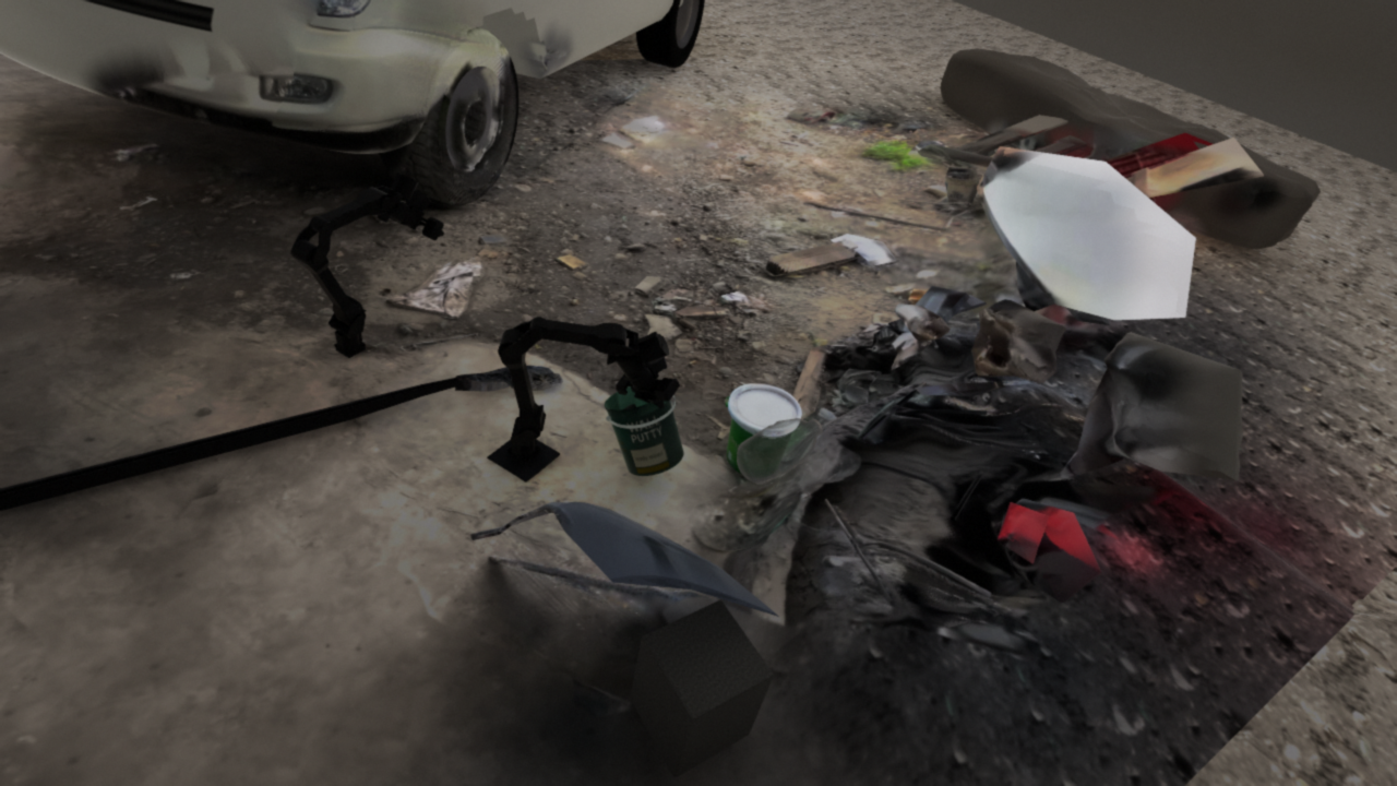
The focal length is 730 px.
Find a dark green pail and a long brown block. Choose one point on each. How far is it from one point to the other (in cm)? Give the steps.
Dark green pail: at (655, 448), depth ≈ 196.2 cm
Long brown block: at (806, 259), depth ≈ 331.6 cm
Gap in the image plane ≈ 96.1 cm
Depth gap = 331.6 - 196.2 = 135.4 cm
Distance = sqrt(gap in the image plane^2 + depth gap^2) = sqrt(96.1^2 + 135.4^2) = 166.0 cm
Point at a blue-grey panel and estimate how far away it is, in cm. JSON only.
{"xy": [604, 543], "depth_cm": 137.8}
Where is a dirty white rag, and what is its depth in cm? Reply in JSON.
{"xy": [452, 298], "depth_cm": 262.4}
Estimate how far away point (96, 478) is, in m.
1.735
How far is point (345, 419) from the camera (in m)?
2.013
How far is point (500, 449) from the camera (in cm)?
205.4
